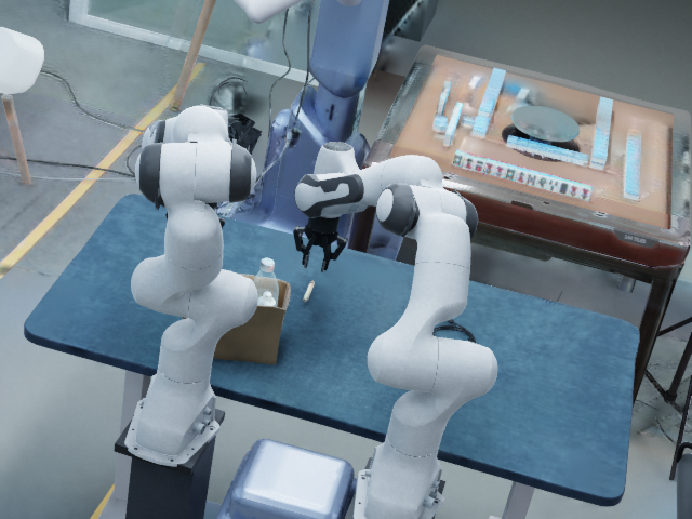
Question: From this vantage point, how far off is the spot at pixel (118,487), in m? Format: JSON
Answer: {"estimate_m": 3.66}

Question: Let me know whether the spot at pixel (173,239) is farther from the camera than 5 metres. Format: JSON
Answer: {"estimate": false}

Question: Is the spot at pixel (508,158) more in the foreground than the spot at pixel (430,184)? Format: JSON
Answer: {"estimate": false}

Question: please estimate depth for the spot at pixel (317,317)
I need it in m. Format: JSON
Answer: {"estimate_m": 3.31}

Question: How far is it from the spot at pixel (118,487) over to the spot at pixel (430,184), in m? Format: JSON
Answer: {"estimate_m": 1.42}

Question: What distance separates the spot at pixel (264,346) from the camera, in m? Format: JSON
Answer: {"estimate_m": 3.08}

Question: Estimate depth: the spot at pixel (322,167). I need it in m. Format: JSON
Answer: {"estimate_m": 3.14}

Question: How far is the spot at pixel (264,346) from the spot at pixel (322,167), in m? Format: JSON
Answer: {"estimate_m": 0.44}

